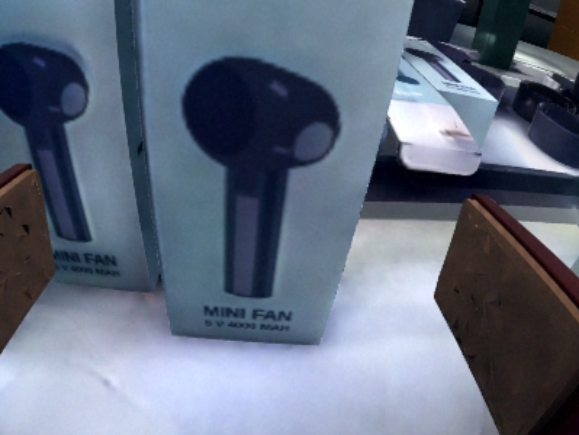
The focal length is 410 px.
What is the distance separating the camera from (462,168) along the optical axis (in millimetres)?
275

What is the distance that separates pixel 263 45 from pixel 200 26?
0.054 ft

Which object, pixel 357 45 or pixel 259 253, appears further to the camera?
pixel 259 253

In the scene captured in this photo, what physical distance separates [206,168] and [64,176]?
2.81 inches

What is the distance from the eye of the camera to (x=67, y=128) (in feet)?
0.449

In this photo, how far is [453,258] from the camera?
0.073 metres

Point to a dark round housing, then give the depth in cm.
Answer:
[550,131], 41.2 cm

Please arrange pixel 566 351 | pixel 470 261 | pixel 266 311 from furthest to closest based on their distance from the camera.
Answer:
pixel 266 311, pixel 470 261, pixel 566 351

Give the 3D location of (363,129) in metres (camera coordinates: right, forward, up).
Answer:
(0.021, 0.115, 0.025)

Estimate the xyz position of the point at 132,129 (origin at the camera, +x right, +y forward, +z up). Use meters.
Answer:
(-0.058, 0.146, 0.034)

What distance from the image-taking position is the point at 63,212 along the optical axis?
0.163m

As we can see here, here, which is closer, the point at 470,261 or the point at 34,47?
the point at 470,261

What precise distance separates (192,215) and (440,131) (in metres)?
0.214

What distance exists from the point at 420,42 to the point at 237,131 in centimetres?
44.3

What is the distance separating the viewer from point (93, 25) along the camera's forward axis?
11.3cm

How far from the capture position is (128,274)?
0.188 meters

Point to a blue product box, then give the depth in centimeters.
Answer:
[308, 50], 10.0 centimeters

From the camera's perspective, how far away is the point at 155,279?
0.659ft

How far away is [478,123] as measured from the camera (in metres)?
0.364
